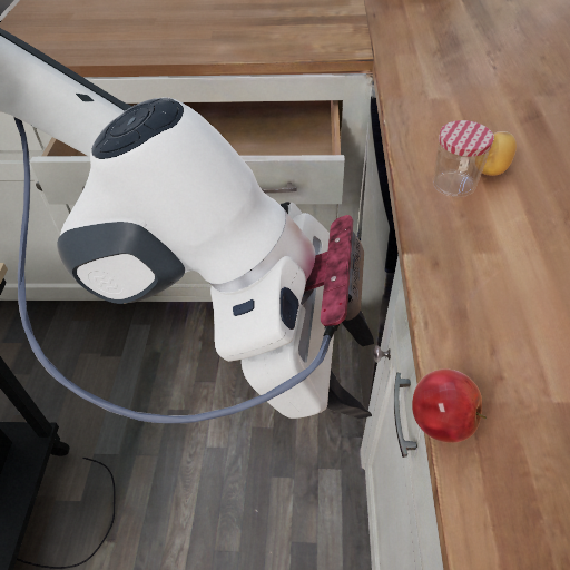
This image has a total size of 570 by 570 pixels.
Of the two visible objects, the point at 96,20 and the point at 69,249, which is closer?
the point at 69,249

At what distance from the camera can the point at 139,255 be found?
1.302ft

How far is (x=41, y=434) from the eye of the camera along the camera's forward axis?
146.6 cm

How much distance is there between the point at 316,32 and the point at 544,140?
631 millimetres

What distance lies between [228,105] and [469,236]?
89.9 cm

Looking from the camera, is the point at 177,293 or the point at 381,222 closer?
the point at 381,222

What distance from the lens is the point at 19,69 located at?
0.43 metres

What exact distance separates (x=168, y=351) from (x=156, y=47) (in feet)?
3.15

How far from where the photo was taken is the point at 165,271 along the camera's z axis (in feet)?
1.35

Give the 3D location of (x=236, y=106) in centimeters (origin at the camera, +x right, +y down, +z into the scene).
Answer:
(-13.4, -49.4, 148.6)

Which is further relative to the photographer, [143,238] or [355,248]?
[355,248]

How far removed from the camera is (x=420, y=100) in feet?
3.62

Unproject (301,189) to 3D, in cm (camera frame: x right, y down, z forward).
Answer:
(3.6, -21.2, 119.6)

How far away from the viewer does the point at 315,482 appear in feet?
4.95

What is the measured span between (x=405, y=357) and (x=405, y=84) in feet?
2.02

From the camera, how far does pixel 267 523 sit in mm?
1438

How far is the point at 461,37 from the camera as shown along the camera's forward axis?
4.232 feet
